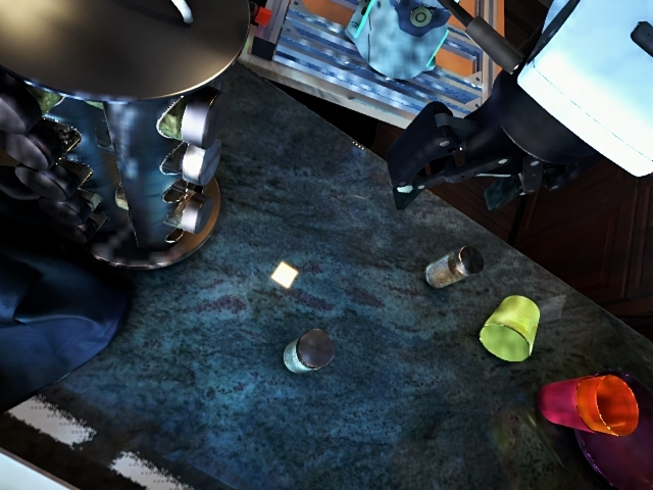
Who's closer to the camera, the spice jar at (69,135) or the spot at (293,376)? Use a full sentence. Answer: Of the spice jar at (69,135) and the spot at (293,376), the lower depth value goes to the spice jar at (69,135).
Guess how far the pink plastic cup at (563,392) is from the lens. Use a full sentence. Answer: In camera coordinates, the pink plastic cup at (563,392) has a depth of 58.4 cm.
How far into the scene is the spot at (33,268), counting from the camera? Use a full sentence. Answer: From where the picture was taken, the spot at (33,268) is about 41.6 cm away.
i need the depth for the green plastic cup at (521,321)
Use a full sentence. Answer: The green plastic cup at (521,321) appears at a camera distance of 59.7 cm.
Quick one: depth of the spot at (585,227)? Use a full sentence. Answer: The spot at (585,227) lies at roughly 140.6 cm from the camera.
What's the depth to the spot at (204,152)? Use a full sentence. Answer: The spot at (204,152) has a depth from the camera of 32.0 cm.
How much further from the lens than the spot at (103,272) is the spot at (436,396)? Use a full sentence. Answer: Seen from the camera, the spot at (436,396) lies further off than the spot at (103,272) by about 8.8 cm.
